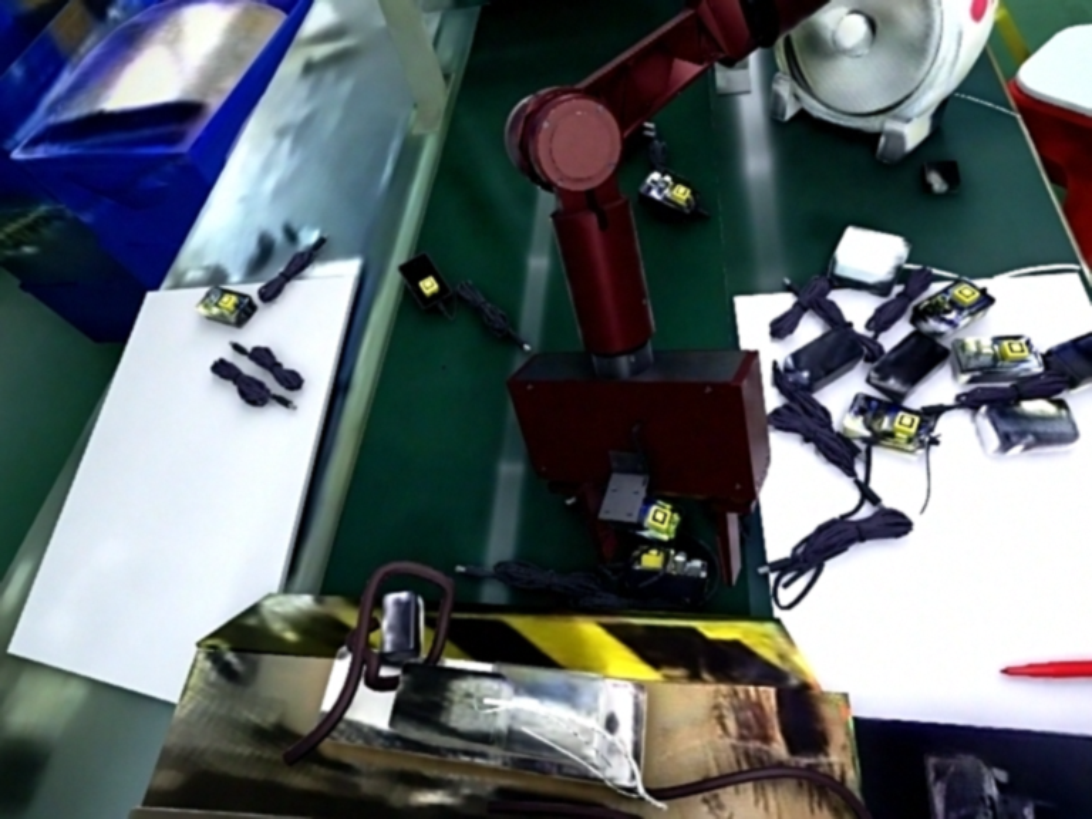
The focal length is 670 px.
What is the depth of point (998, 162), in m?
0.782
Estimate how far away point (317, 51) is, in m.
1.220
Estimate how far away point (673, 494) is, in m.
0.446
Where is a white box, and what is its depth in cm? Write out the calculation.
Position in the image: (878, 273)
Opposite edges: (860, 291), (876, 231)
Apparent span = sqrt((876 - 860)**2 + (291 - 231)**2) = 62 px
Physical span ~ 6.5 cm
Distance from the camera = focal length * physical span / apparent span = 670 * 6.5 / 62 = 70.2 cm
